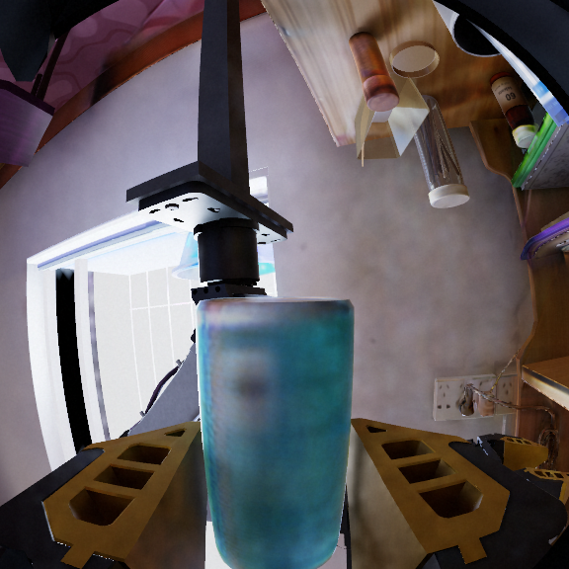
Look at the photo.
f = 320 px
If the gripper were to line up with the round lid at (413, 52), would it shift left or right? Right, no doubt.
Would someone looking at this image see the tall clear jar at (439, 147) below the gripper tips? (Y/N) N.
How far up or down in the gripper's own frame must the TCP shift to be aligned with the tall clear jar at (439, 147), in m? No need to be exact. It's 0.13 meters up in the gripper's frame.
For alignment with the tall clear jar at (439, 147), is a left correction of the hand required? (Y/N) N
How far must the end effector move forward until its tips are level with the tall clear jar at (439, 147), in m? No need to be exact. Around 0.33 meters to go.
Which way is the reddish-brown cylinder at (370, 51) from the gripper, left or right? Pretty sure it's right.
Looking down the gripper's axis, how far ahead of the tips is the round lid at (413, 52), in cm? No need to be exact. 29 centimeters forward.
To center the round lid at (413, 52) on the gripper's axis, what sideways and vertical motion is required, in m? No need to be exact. It's 0.17 meters right and 0.25 meters up.
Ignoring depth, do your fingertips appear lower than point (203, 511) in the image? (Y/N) N.
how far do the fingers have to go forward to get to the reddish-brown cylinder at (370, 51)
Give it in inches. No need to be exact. 10 inches in the pointing direction.
